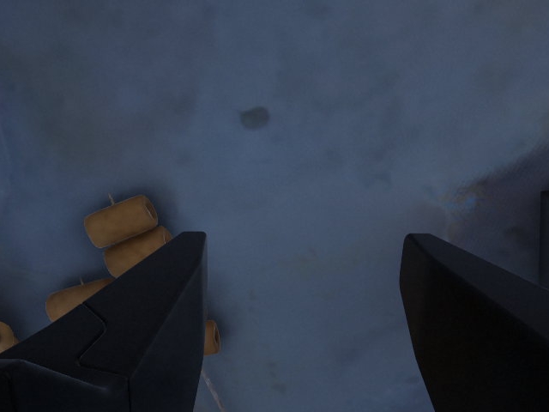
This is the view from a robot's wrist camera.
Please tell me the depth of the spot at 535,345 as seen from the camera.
2.8 in
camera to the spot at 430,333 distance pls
3.8 in
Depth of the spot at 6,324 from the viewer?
15.4 in
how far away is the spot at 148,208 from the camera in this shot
14.3 in
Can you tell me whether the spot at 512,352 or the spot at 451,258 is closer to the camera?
the spot at 512,352
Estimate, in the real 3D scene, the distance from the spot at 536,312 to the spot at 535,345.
0.3 in
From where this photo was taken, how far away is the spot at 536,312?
3.0 in
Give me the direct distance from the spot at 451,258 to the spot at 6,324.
13.9 in
